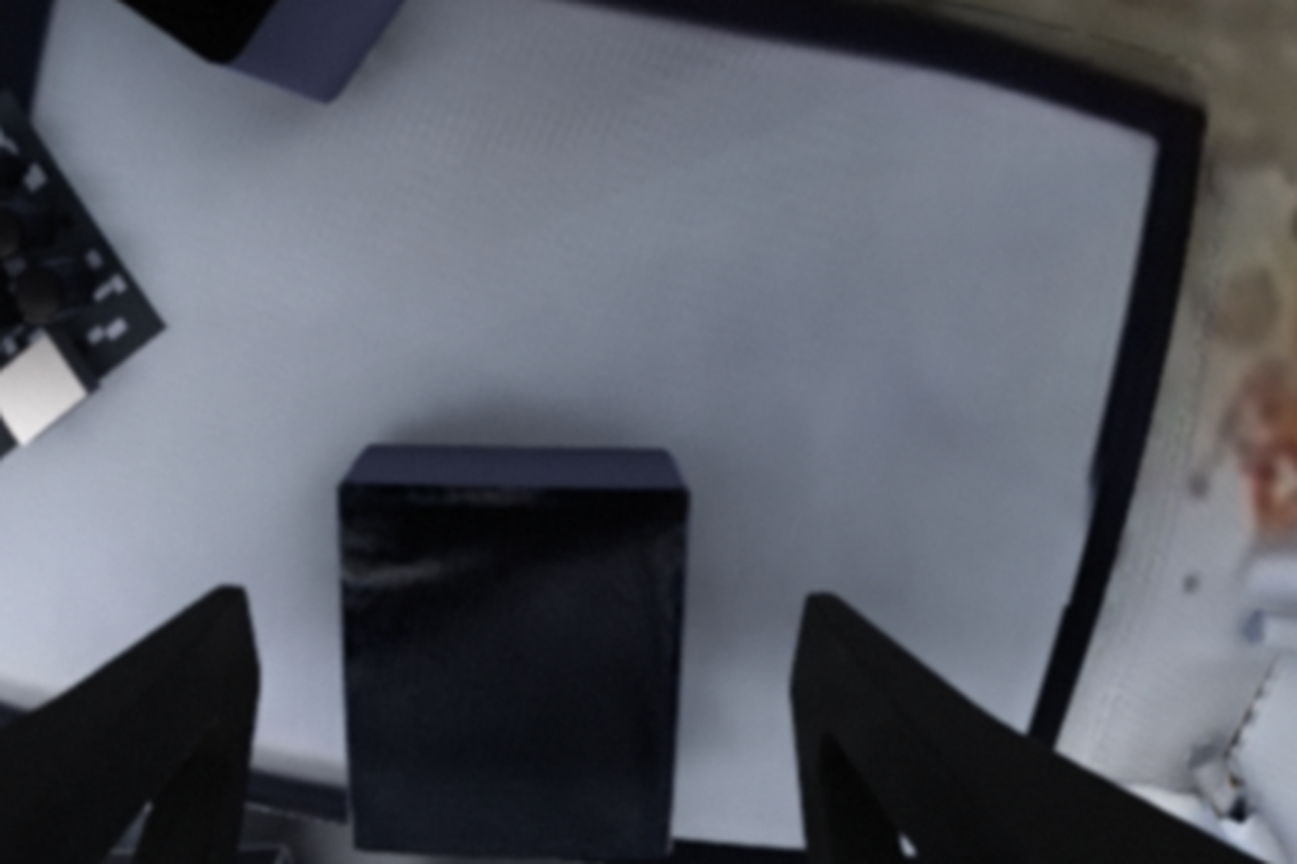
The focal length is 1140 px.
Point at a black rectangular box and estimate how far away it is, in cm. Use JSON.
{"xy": [470, 712], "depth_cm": 13.4}
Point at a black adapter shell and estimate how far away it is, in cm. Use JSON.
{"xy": [270, 6], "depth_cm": 9.9}
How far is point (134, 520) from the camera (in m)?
0.16
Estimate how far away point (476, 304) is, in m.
0.15
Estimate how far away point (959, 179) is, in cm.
15.0
